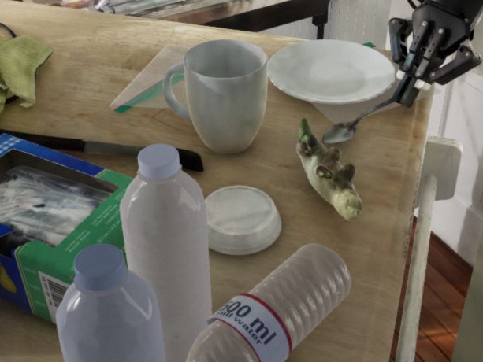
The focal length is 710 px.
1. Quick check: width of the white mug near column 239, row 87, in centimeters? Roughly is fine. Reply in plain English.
Measured across, the white mug near column 239, row 87 comes to 11 centimetres.
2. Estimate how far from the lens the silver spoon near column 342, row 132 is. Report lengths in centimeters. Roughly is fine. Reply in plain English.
The distance from the camera to the silver spoon near column 342, row 132 is 84 centimetres.
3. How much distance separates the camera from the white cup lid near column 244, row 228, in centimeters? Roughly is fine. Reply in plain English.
The white cup lid near column 244, row 228 lies at roughly 70 centimetres from the camera.
